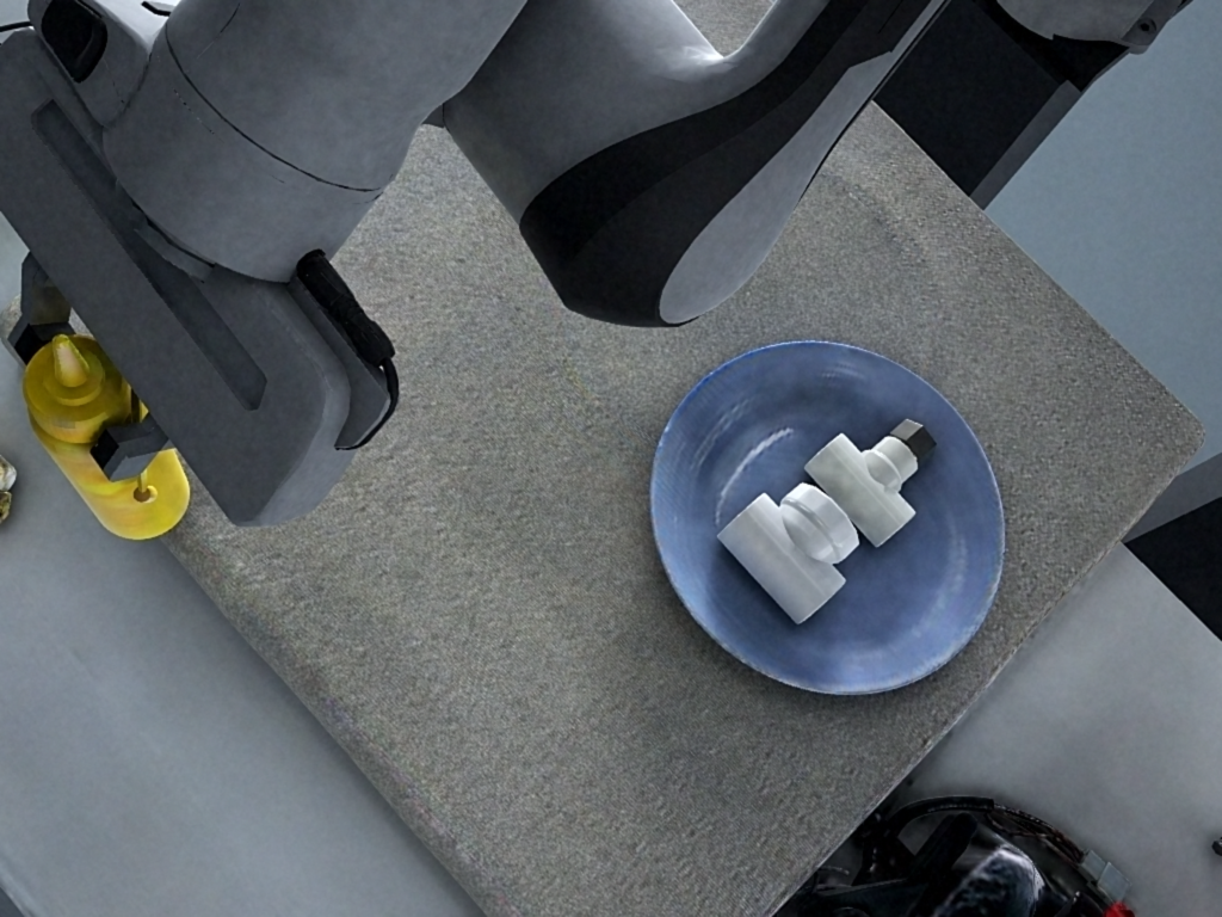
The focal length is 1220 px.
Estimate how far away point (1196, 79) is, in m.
1.881
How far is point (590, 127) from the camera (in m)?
0.406
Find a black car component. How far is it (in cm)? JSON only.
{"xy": [974, 873], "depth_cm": 63.7}
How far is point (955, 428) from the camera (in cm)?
70.2
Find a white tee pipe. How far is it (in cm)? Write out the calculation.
Location: (808, 523)
Opposite edges: (756, 499), (839, 588)
Apparent span = sqrt((839 - 756)**2 + (588 - 499)**2) = 122 px
Real span ~ 6.3 cm
Depth = focal length * real span / apparent span = 1220 * 6.3 / 122 = 63.0 cm
